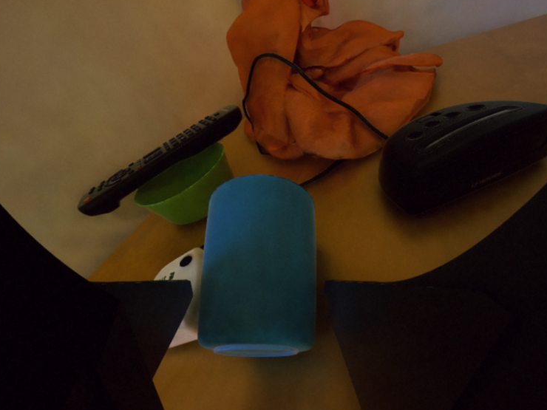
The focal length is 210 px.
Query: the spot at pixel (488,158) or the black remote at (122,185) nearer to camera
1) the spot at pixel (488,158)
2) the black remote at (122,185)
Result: 1
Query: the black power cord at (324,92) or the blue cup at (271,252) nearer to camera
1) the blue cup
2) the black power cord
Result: 1
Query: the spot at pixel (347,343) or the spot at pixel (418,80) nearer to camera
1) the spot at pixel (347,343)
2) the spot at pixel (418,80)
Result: 1
